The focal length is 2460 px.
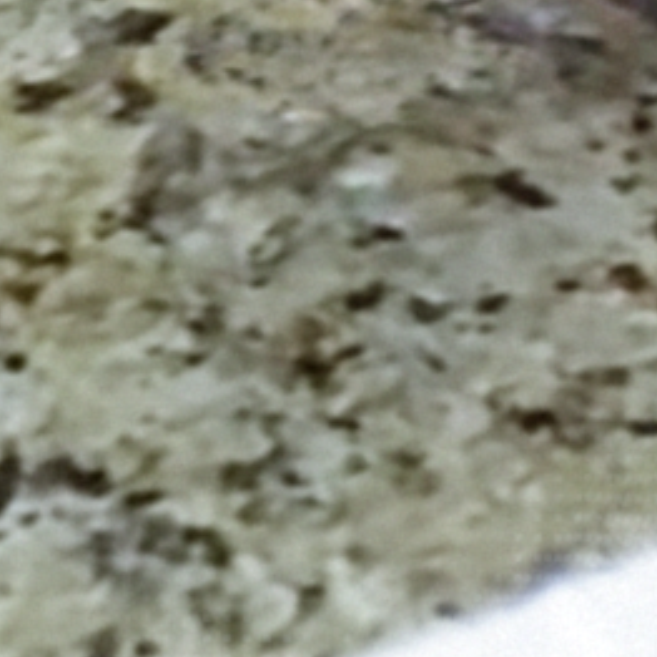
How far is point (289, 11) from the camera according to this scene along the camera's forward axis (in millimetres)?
385

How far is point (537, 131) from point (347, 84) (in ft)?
0.101

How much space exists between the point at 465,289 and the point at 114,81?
0.070 m

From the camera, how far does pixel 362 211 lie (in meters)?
0.353

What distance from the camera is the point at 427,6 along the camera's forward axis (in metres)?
0.384

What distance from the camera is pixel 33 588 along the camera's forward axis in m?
0.311

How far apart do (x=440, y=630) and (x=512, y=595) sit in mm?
10

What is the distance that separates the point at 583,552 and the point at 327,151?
0.082m

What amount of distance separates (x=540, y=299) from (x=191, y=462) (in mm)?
54

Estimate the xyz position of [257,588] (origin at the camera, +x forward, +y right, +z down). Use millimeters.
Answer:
(309, -9, 32)

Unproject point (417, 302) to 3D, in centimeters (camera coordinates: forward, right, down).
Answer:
(34.1, 1.2, -0.4)

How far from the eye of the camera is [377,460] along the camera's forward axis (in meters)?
0.322

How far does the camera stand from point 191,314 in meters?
0.341

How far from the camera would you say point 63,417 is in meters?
0.330

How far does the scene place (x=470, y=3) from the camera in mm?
384

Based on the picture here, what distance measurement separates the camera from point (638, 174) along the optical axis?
0.356 m

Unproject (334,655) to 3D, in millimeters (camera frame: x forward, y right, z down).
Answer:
(301, 1, 40)

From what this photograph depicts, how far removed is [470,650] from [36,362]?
0.076 metres
